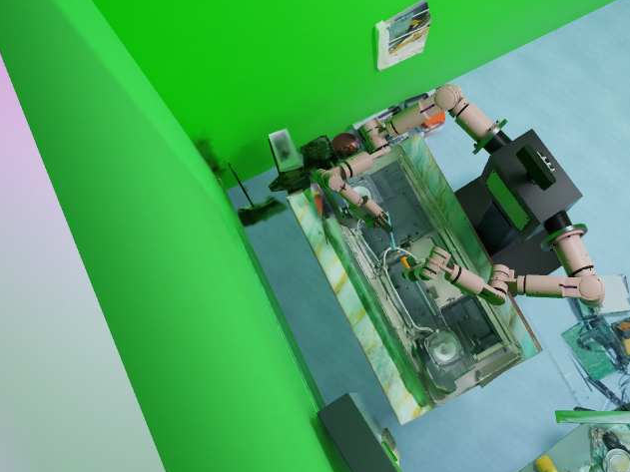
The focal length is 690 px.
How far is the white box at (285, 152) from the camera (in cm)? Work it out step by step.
Actual size ≈ 18.5 cm
Endpoints: (278, 130), (291, 169)
Size in the image = √((291 - 278)² + (169 - 130)²) = 41 px
Depth = focal length × actual size / size in the image = 690 × 18.5 / 41 = 311.3 cm
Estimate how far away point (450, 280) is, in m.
2.234
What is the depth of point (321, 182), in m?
2.380
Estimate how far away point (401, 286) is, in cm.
264.1
